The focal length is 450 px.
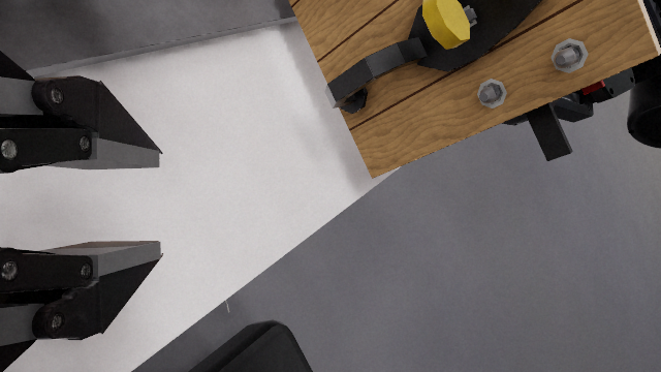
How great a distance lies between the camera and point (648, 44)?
0.678ft

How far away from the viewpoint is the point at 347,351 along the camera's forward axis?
1336mm

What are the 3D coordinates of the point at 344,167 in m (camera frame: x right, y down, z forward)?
(0.011, -0.015, 0.361)

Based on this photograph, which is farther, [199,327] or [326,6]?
[199,327]

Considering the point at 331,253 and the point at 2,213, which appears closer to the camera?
the point at 2,213

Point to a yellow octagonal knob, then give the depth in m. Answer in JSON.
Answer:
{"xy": [445, 14], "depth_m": 0.219}

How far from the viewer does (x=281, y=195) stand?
310 mm

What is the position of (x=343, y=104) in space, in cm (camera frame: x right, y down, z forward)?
(0.9, -5.6, 30.8)

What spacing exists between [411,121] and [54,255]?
0.763 ft

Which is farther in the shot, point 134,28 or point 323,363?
point 323,363

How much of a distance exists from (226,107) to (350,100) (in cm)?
8.5

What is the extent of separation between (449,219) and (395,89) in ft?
5.556

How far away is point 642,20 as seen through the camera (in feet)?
0.673

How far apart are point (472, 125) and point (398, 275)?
1.371 metres

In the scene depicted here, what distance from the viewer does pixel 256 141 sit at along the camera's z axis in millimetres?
310

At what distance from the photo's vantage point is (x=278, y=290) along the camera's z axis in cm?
123.6

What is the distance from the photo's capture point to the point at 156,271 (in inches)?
9.40

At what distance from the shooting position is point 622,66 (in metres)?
0.215
